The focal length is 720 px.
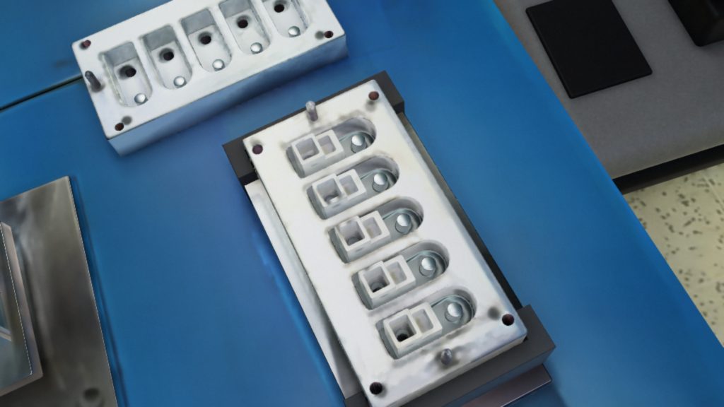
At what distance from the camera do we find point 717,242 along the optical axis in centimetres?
130.2

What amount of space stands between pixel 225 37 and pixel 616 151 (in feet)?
2.87

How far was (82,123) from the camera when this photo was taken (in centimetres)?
46.4

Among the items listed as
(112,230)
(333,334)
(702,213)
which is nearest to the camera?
(333,334)

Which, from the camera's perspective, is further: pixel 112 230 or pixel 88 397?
pixel 112 230

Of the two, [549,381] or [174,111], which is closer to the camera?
[549,381]

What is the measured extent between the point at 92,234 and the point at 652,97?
102.7cm

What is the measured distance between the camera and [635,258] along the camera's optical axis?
402mm

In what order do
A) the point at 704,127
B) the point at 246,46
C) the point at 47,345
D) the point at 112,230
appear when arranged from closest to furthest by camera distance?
the point at 47,345 → the point at 112,230 → the point at 246,46 → the point at 704,127

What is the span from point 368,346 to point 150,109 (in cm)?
20.7

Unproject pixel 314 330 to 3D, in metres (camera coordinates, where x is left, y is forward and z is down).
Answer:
(0.024, 0.364, 0.064)

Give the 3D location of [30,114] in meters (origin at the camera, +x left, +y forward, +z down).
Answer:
(0.216, 0.470, -0.058)

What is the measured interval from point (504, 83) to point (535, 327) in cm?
17.3

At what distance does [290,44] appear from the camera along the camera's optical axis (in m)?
0.45

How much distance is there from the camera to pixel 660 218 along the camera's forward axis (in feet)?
4.36

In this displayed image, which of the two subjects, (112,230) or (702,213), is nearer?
(112,230)

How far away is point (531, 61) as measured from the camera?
0.46m

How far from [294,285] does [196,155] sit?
0.12m

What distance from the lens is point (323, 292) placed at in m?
0.35

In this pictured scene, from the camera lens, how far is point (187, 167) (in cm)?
44.6

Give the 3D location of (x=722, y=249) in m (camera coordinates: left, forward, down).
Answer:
(-0.649, 1.296, 0.082)

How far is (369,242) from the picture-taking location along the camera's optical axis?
34.9cm

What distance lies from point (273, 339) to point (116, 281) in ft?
0.33
